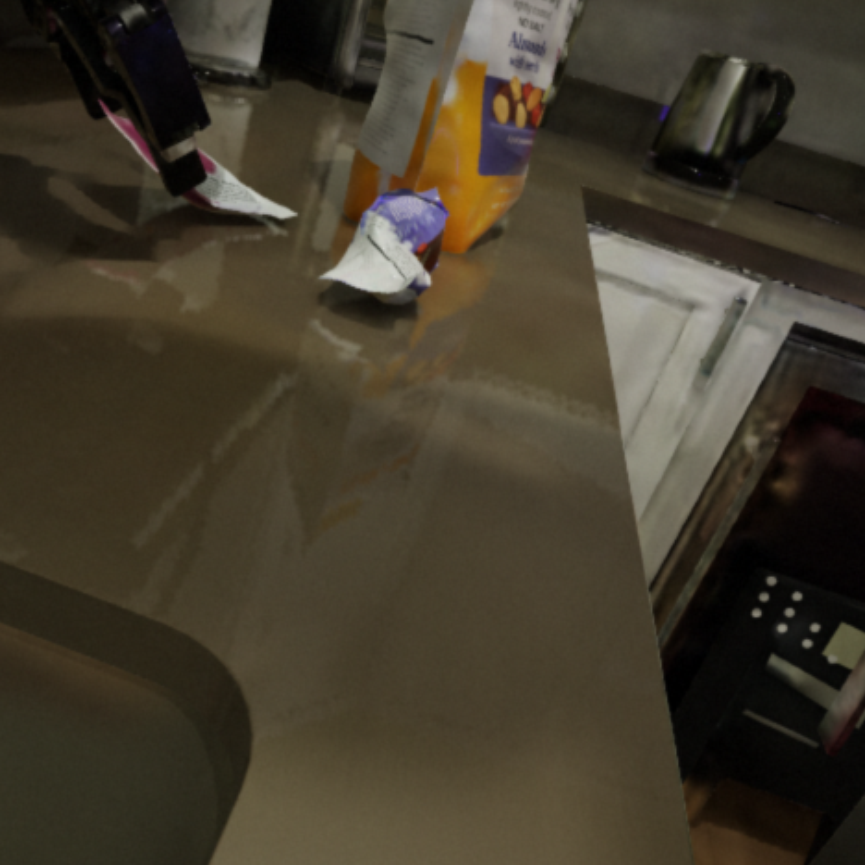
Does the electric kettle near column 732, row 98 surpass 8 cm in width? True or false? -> true
